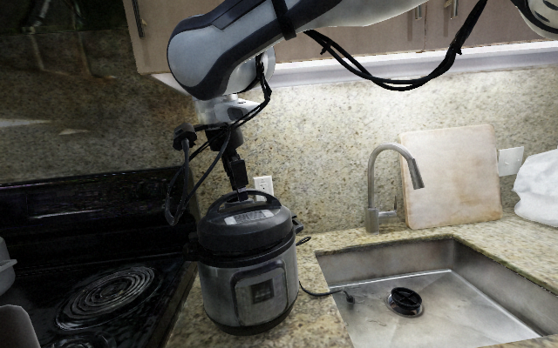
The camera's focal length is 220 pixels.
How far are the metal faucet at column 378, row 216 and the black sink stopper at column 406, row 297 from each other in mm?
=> 270
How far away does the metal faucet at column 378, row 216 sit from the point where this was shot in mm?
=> 845
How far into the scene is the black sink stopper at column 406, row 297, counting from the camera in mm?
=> 710
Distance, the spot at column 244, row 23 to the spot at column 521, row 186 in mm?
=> 1159
